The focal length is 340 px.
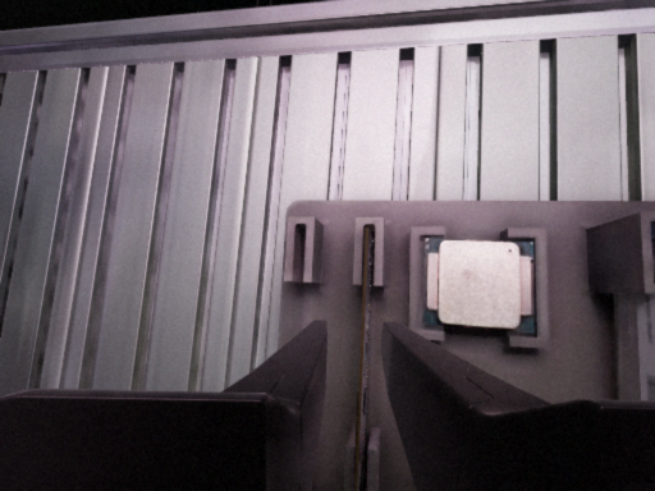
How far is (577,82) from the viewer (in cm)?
19.3

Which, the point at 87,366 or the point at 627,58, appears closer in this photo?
the point at 627,58

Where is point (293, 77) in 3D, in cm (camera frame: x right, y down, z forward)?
(-2.3, -11.2, 22.7)

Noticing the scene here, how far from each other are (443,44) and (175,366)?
0.262 metres

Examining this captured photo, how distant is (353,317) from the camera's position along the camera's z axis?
19.3 centimetres

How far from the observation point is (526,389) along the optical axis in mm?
173

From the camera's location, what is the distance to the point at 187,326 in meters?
0.219

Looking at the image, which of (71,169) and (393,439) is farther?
(71,169)

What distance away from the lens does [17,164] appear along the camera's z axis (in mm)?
262

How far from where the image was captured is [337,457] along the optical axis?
18.5cm

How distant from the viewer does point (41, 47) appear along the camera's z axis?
285 mm

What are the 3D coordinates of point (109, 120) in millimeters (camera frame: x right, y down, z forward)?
(-160, -91, 251)

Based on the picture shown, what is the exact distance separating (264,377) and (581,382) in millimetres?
179

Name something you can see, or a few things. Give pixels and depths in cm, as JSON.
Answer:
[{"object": "silver processor", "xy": [484, 271], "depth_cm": 16.9}, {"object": "ram module", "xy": [360, 487], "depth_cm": 16.1}]

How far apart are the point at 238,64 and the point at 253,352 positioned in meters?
0.193

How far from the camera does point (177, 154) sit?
23.6cm

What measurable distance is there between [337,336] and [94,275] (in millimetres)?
175

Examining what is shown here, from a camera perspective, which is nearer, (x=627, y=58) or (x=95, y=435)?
(x=95, y=435)
